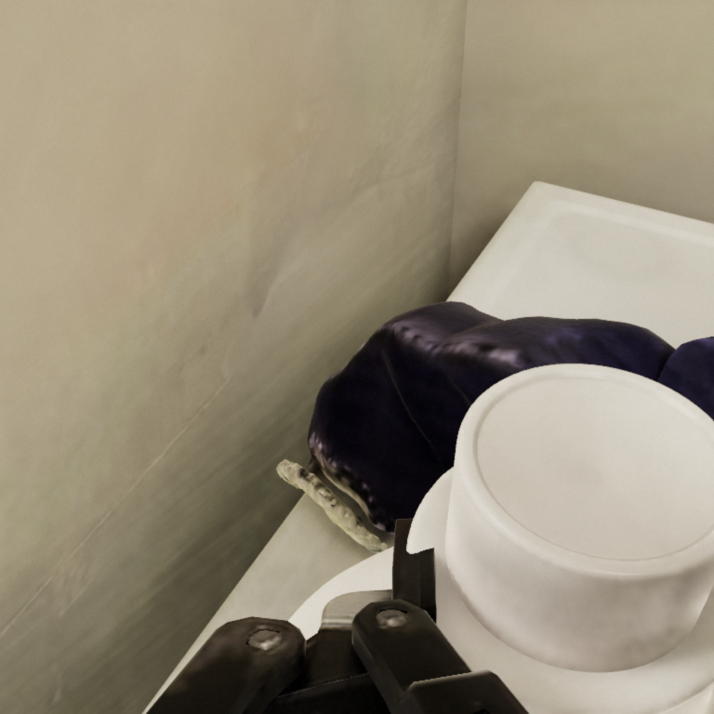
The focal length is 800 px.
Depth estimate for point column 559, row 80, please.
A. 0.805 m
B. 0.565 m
A
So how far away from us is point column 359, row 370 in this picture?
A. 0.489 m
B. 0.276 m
A
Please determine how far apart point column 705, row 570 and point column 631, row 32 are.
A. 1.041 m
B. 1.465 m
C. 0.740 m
C
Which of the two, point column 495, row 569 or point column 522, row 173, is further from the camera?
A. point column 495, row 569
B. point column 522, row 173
B
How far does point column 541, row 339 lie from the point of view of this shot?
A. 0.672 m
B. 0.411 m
B
